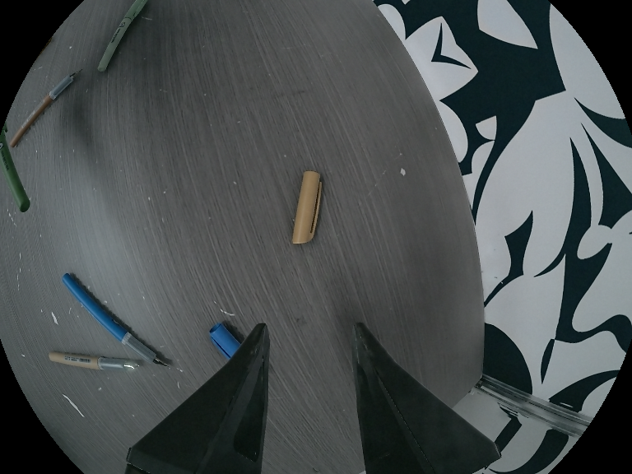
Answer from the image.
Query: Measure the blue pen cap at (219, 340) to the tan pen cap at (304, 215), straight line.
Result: The actual distance between the blue pen cap at (219, 340) and the tan pen cap at (304, 215) is close to 12 cm.
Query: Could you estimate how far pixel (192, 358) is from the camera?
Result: Pixel (192, 358) sits 15 cm from the camera.
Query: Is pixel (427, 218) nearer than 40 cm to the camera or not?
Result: yes
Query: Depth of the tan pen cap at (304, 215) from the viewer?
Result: Judging by eye, the tan pen cap at (304, 215) is 17 cm from the camera.
